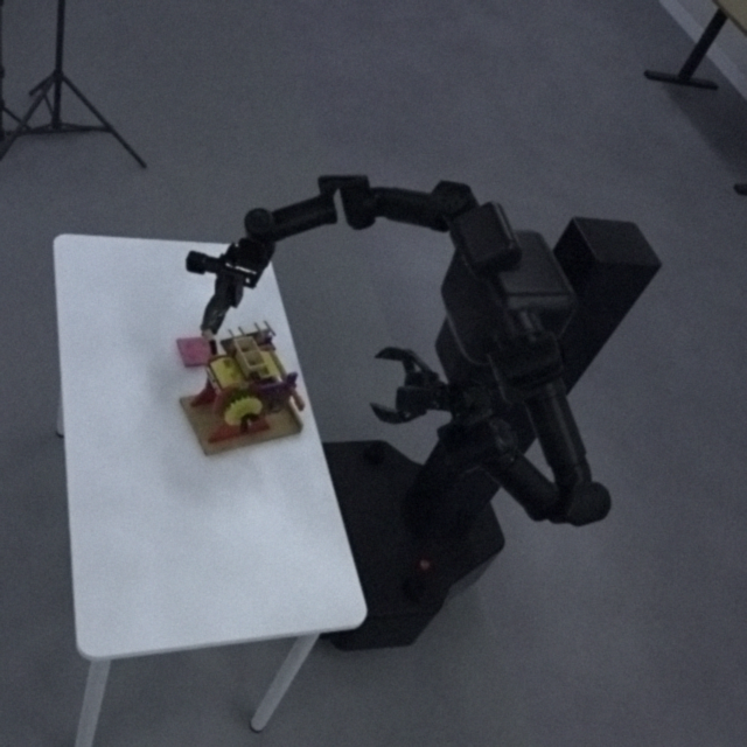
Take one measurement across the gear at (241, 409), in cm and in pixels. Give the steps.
Real size ≈ 8.3 cm
Opposite edges: (225, 419), (257, 400)
Apparent size = √((257 − 225)² + (419 − 400)²) = 37 px
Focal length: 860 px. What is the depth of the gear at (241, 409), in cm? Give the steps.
Distance = focal length × real size / apparent size = 860 × 8.3 / 37 = 192.9 cm
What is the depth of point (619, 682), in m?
2.87
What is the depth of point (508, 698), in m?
2.71
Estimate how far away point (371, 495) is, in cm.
267.3
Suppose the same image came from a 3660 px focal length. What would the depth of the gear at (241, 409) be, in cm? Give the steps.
Distance = focal length × real size / apparent size = 3660 × 8.3 / 37 = 821.0 cm
